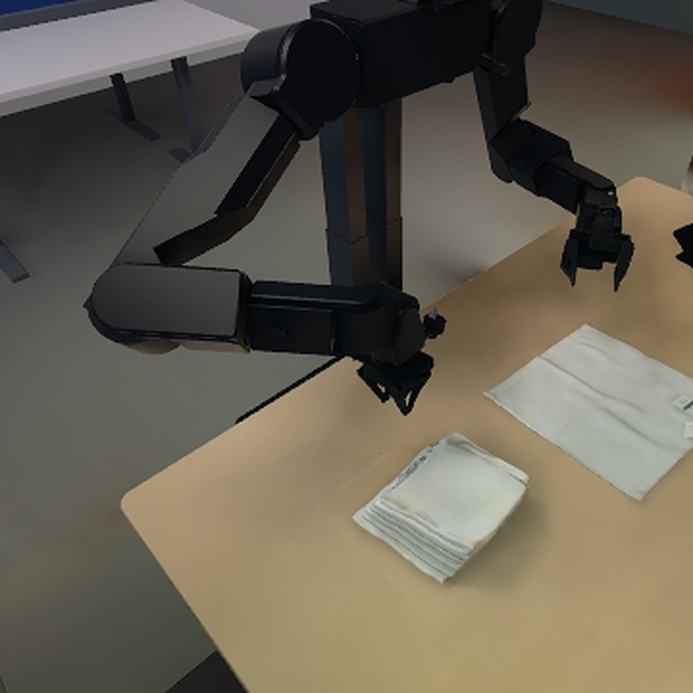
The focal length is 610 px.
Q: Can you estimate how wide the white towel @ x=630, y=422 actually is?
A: 0.299 m
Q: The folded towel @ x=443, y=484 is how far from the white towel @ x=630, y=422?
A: 0.378 m
